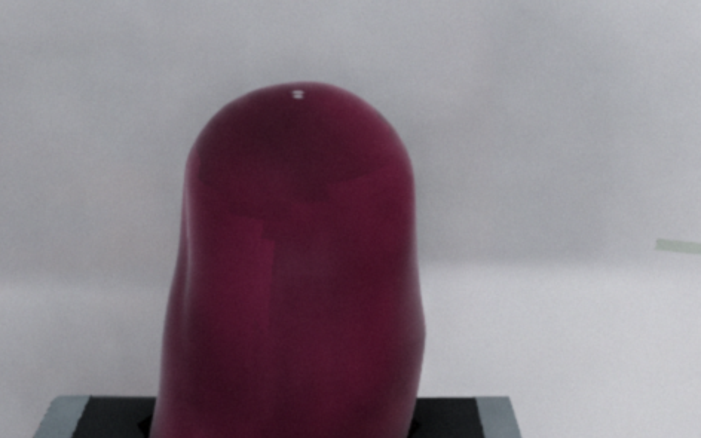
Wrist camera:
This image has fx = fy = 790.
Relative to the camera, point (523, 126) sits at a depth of 6 inches.
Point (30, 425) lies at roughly 7 inches from the camera.
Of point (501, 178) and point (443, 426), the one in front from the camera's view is point (443, 426).
